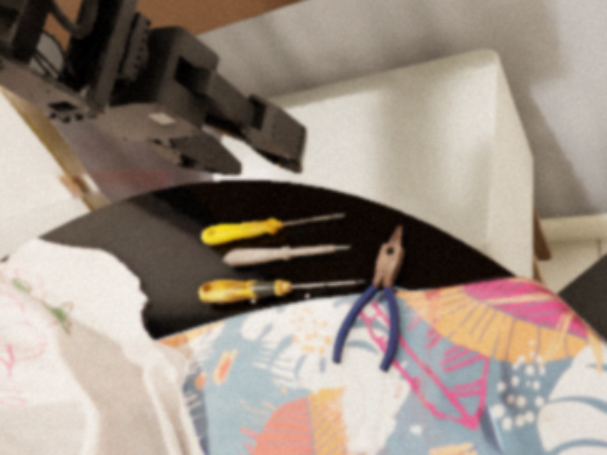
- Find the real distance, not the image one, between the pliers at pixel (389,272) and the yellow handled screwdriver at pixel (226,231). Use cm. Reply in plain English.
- The pliers at pixel (389,272) and the yellow handled screwdriver at pixel (226,231) are 19.1 centimetres apart.
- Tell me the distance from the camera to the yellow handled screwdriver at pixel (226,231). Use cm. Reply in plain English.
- Seen from the camera, the yellow handled screwdriver at pixel (226,231) lies at a depth of 64.5 centimetres.
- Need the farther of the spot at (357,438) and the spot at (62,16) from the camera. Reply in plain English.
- Of the pair the spot at (357,438) and the spot at (62,16), the one farther out is the spot at (357,438).
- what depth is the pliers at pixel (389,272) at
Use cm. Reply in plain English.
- From the viewpoint of this photo, the pliers at pixel (389,272) are 53.2 centimetres away.
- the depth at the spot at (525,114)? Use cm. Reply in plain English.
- The distance between the lens and the spot at (525,114) is 110.3 centimetres.
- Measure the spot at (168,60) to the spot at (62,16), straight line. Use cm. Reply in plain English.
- The direct distance between the spot at (168,60) and the spot at (62,16) works out to 6.6 centimetres.
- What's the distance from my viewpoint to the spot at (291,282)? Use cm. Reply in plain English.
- The spot at (291,282) appears at a camera distance of 58.6 centimetres.
